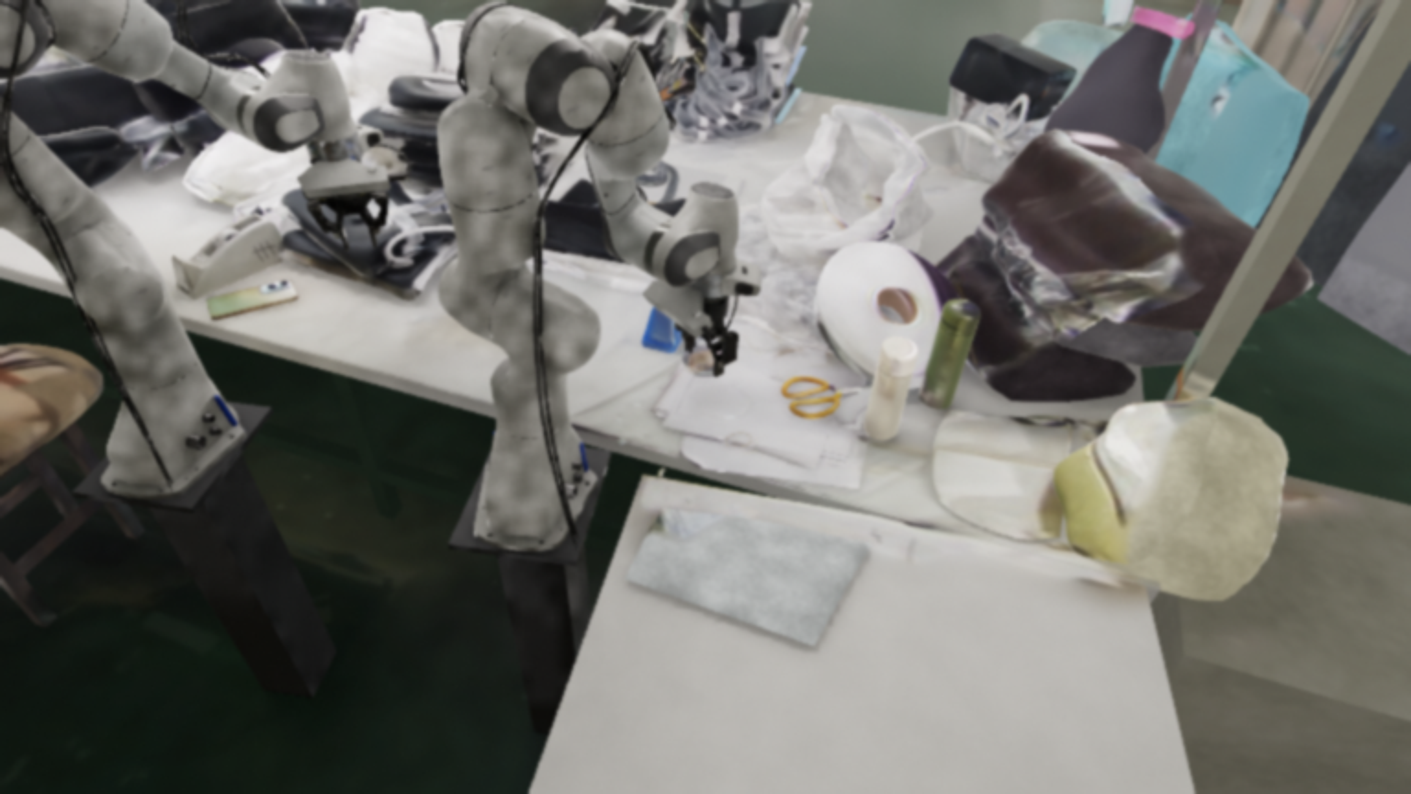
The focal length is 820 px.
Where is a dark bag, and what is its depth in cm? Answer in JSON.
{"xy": [1070, 320], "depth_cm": 146.7}
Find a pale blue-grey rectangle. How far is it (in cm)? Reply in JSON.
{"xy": [801, 565], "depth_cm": 123.5}
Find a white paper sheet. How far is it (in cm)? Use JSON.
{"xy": [741, 401], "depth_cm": 151.5}
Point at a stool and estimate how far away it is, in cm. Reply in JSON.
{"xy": [52, 381], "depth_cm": 176.1}
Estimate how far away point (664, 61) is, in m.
2.517
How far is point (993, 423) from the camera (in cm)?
149.5
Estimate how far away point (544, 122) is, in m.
0.892
